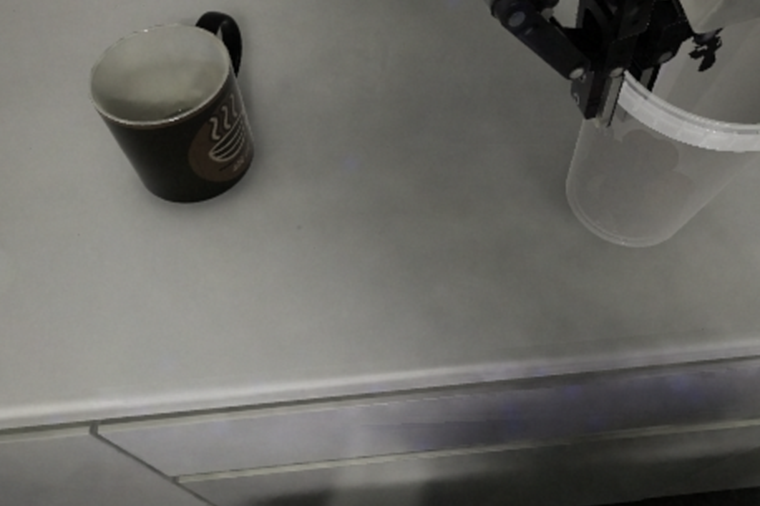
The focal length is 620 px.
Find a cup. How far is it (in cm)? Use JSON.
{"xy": [143, 82], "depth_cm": 44.0}
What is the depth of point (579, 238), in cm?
41.6
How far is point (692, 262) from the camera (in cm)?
40.3
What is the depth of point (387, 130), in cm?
47.6
